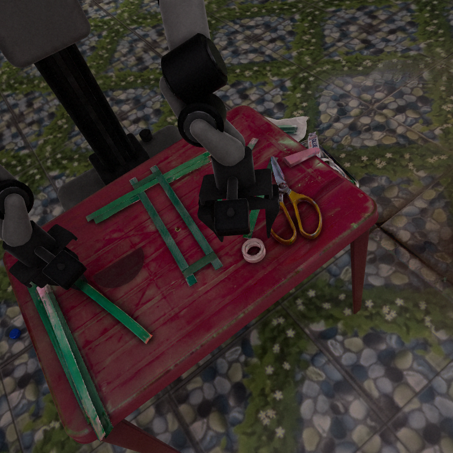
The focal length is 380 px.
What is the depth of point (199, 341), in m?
0.59
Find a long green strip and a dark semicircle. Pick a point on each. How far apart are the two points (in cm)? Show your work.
Long green strip: pixel (126, 319), depth ≈ 62.2 cm
Dark semicircle: pixel (105, 278), depth ≈ 68.3 cm
Gap in the image plane ≈ 8.1 cm
Depth gap = 68.3 − 62.2 = 6.1 cm
Total distance = √(gap in the image plane² + depth gap²) = √(8.1² + 6.1²) = 10.1 cm
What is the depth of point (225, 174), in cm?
50.7
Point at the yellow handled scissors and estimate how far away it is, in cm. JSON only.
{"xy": [279, 179], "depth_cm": 73.3}
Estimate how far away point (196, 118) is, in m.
0.46
